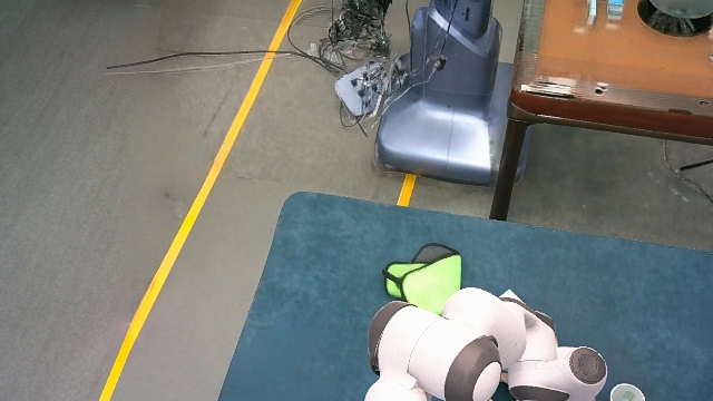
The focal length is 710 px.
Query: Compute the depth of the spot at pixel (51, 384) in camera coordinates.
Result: 2.5m
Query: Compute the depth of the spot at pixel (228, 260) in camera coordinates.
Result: 2.8m
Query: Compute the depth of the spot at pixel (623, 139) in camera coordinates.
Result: 3.0m
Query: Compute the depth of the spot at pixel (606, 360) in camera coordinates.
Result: 1.7m
